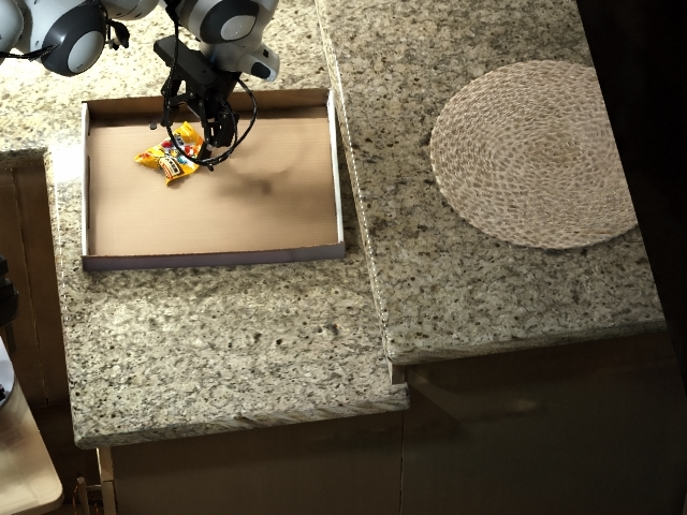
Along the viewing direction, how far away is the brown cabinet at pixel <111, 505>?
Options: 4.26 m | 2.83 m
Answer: 4.26 m
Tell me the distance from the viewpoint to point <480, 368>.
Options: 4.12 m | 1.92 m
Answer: 4.12 m
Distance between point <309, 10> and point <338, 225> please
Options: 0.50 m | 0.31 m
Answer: 0.50 m
